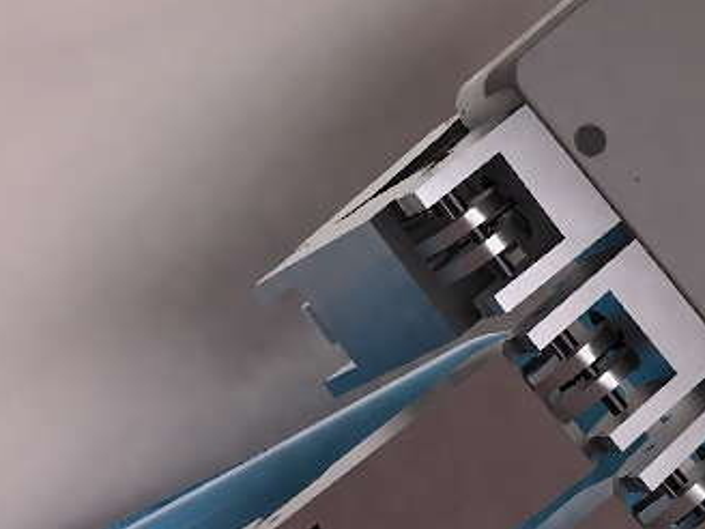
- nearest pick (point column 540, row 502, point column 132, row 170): Point column 540, row 502.
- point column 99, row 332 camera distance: 32.0 in.
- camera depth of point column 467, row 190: 27.7 in.
